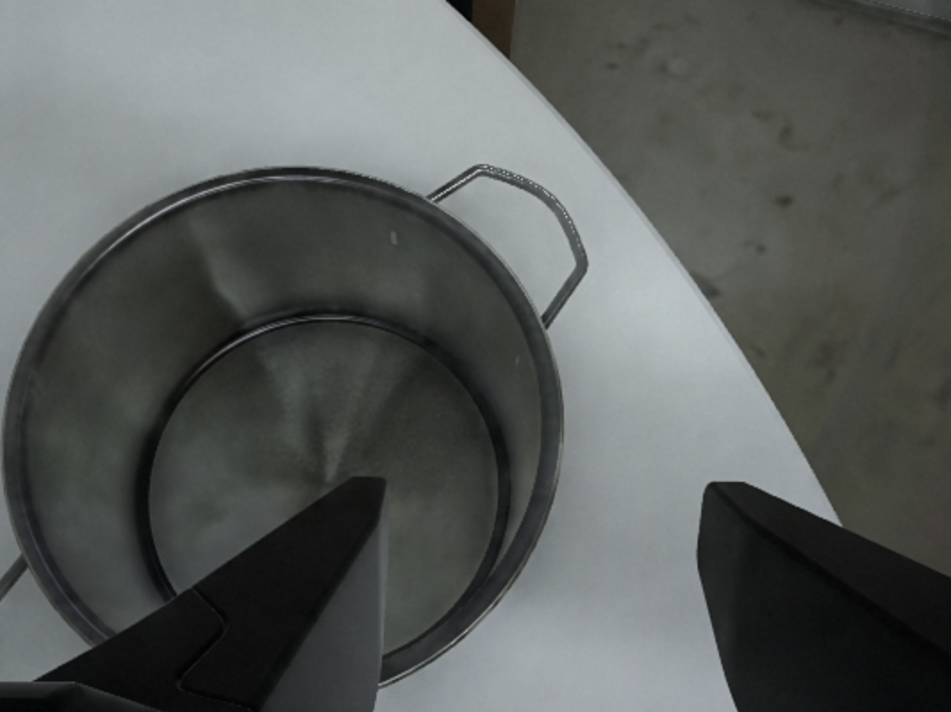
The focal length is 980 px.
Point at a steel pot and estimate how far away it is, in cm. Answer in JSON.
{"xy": [182, 407], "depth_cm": 23.7}
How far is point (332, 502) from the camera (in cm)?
9.5
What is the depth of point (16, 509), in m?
0.162
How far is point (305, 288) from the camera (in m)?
0.230
